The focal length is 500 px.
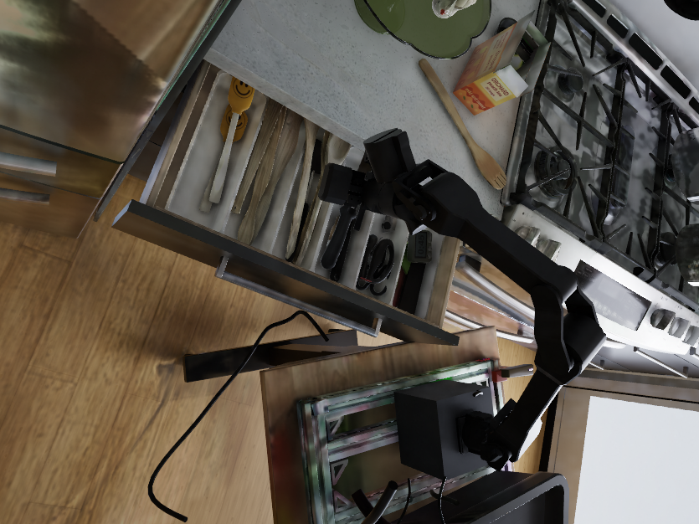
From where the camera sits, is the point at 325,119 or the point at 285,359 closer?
the point at 325,119

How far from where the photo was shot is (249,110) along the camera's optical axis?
3.040 feet

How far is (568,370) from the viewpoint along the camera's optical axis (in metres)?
0.632

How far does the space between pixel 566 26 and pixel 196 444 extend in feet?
4.975

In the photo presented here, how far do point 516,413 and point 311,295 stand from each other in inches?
15.37

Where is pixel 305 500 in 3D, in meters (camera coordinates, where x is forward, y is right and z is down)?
(0.927, -0.083, 0.436)

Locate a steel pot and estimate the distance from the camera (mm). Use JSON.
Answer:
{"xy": [696, 244], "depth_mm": 1288}

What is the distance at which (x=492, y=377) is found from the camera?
1.170m

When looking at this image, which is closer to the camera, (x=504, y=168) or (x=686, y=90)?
(x=504, y=168)

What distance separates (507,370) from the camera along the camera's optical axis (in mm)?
1158

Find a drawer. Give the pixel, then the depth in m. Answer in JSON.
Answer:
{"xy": [153, 221], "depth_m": 0.710}

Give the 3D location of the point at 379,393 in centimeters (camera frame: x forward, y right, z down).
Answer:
(100.0, 5.8, 25.9)

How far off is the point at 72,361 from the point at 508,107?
130.3 centimetres

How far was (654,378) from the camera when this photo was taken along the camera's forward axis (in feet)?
7.114

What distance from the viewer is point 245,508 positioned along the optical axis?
5.293ft

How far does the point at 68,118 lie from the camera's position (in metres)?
0.559

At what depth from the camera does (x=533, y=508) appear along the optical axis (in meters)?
1.021

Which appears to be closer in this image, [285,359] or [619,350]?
[285,359]

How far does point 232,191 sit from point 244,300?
2.831 feet
